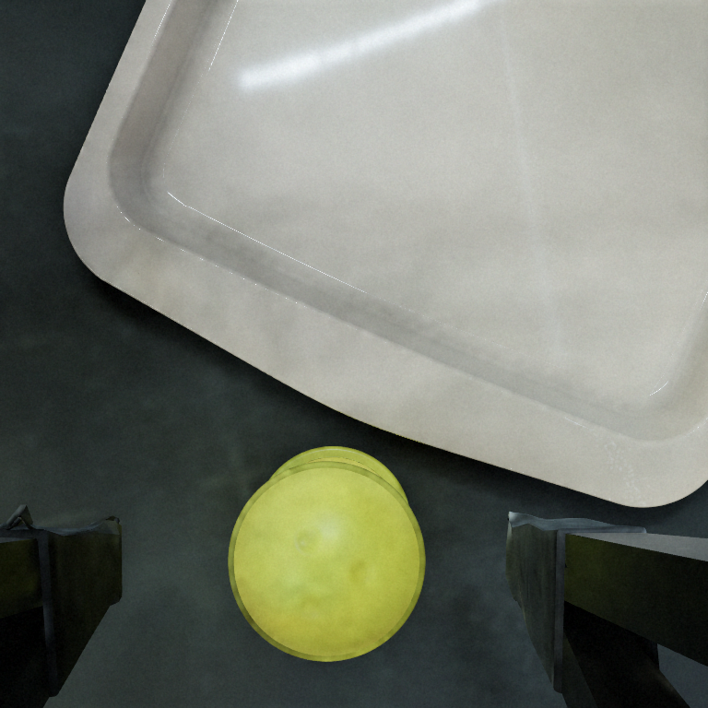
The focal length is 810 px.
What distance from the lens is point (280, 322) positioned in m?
0.167

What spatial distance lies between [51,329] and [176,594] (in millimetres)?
65

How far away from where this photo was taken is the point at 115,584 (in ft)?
0.441

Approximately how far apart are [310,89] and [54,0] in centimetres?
6.3

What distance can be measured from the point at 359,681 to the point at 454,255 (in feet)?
0.313

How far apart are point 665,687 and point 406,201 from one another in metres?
0.111

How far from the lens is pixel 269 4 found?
7.17 inches

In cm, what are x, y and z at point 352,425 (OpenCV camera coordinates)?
(0.0, 1.6, 17.9)

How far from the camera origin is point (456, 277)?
0.178 metres

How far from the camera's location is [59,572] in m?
0.115

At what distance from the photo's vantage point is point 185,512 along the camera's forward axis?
0.582ft

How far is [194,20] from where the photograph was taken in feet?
0.581

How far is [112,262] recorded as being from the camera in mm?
167

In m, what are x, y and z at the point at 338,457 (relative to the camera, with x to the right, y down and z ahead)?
(-0.003, 0.023, 0.175)
